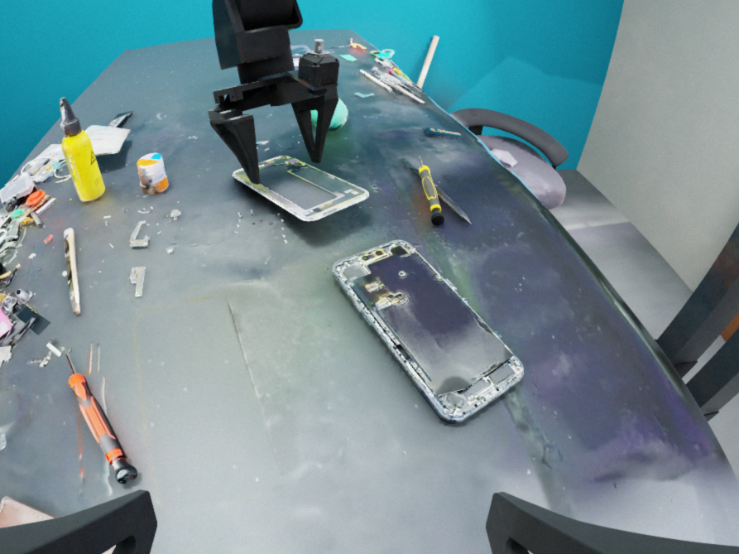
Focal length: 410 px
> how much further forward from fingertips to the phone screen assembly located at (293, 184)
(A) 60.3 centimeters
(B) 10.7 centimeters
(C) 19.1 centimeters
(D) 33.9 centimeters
D
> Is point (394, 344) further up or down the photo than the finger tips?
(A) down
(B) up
B
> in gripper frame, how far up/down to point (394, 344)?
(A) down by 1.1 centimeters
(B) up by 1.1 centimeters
A
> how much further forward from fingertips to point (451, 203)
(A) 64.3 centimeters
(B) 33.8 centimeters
B
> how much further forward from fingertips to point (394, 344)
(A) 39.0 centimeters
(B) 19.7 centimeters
B
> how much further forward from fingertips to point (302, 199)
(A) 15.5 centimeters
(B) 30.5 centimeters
B
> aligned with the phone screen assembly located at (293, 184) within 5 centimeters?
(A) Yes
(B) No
B
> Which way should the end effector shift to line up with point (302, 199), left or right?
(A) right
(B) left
B
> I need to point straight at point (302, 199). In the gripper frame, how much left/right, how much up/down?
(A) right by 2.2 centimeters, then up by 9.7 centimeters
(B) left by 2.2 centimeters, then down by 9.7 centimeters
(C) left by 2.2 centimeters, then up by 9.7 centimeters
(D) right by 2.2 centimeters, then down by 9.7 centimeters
C
